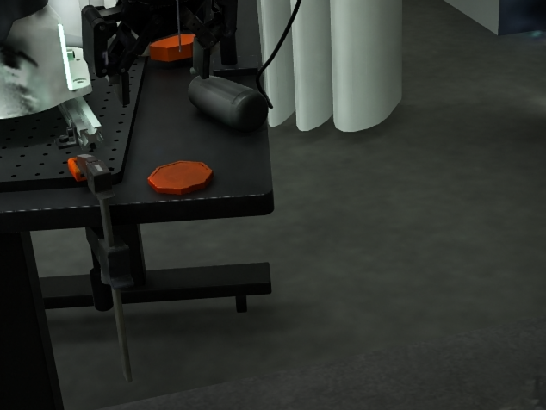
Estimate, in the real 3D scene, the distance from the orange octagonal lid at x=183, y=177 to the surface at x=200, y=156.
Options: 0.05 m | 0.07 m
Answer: 0.07 m
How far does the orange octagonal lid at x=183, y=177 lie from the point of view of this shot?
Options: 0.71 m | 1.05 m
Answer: 1.05 m
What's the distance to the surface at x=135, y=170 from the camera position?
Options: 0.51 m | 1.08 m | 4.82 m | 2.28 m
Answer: 1.08 m
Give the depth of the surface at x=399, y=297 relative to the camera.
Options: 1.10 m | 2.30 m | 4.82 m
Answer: 2.30 m
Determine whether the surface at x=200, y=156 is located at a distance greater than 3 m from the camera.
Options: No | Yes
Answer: No
